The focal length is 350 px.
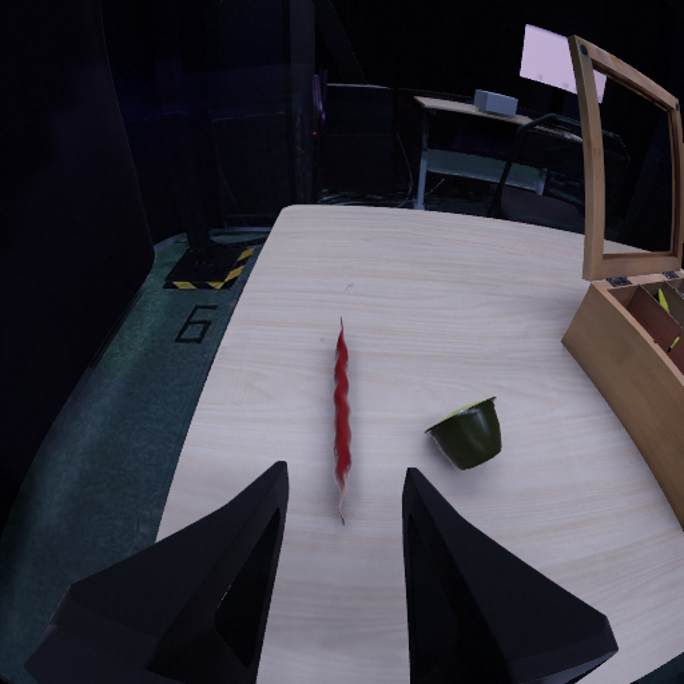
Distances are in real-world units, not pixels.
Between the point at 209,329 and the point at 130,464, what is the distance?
1.869ft

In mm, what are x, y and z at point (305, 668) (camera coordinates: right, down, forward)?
(-20, 175, 128)

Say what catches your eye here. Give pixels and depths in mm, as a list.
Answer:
- red stick sachet (341, 401): 221 mm
- green capsule (472, 438): 192 mm

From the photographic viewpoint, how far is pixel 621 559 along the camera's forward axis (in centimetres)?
15.4

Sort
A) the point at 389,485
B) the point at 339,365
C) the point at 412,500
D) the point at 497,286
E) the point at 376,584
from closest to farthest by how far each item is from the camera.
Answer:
the point at 412,500, the point at 376,584, the point at 389,485, the point at 339,365, the point at 497,286

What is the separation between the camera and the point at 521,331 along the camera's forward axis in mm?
315

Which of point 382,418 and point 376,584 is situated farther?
point 382,418

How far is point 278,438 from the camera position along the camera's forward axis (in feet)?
0.769

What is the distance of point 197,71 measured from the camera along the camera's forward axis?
3.295 feet

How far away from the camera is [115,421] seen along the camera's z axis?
3.015 ft

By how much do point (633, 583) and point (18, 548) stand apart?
1.300 metres

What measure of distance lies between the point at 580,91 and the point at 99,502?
3.996ft

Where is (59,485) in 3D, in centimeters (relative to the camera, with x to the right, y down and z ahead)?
(-84.7, 43.0, 73.8)

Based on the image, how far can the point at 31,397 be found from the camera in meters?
0.653

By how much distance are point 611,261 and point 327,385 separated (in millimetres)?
286

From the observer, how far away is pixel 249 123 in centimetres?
130.6

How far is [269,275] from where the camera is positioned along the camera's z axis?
0.374 meters

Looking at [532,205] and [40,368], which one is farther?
[532,205]
